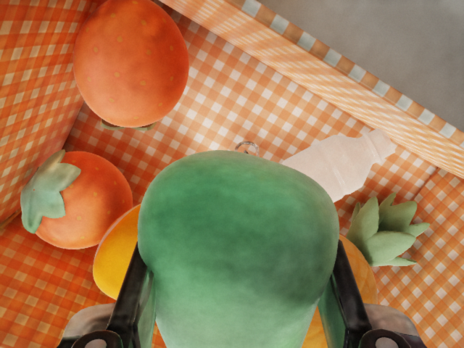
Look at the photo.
TCP correction for the red toy fruit at (125, 43) (centimetres) ... left 4.4, up 5.8
sideways offset of the orange-red toy fruit at (80, 193) from fingertips (centimetres) ... left 7.5
the toy pineapple at (369, 224) separation from fingertips (centimetres) ... 12.6
